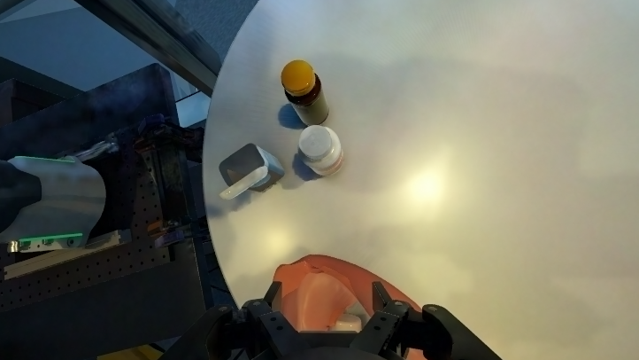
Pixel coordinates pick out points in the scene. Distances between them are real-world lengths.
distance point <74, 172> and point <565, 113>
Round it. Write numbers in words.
Eighty-one centimetres
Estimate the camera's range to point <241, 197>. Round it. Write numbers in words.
Thirty-eight centimetres
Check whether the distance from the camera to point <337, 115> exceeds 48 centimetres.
No
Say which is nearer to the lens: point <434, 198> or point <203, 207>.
Point <434, 198>
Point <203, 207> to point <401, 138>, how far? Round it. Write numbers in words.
One hundred twenty-nine centimetres
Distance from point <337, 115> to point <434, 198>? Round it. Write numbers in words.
Nineteen centimetres
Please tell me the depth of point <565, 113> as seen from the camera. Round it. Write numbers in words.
Thirty-one centimetres
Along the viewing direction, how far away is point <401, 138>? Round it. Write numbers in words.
Thirty-five centimetres
